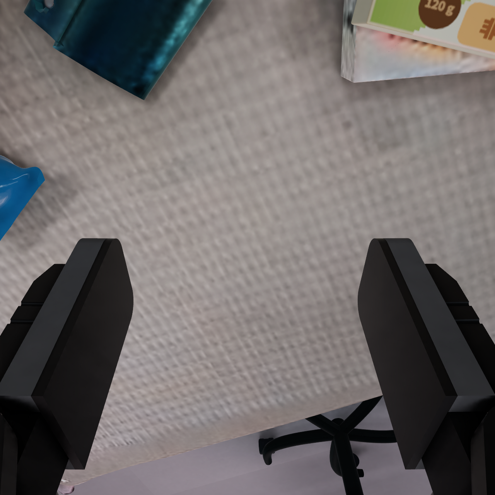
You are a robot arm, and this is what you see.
The gripper's remaining advance to be level with point 386,50 is 149 mm.
Moving straight along its axis, the tool tip reaches the level of point 483,69 after 148 mm.
I need to move sideways to line up with point 386,50, and the move is 67 mm to the right.
The distance from the fingertips to point 473,41 is 156 mm.
